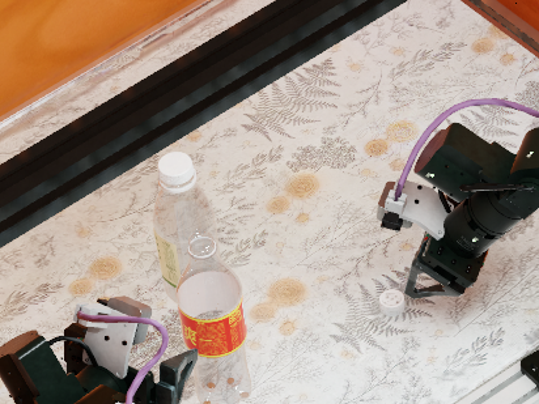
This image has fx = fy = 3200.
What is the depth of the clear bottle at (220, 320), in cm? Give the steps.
Physical size ≈ 7.1 cm
Edge pixels: (180, 325), (245, 317)
Apparent size = √((245 − 180)² + (325 − 317)²) = 65 px
Distance from the camera = focal length × physical size ÷ apparent size = 3200 × 7.1 ÷ 65 = 349.5 cm
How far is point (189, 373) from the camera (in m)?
3.358
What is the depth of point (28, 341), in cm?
322.7
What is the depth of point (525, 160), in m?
3.369
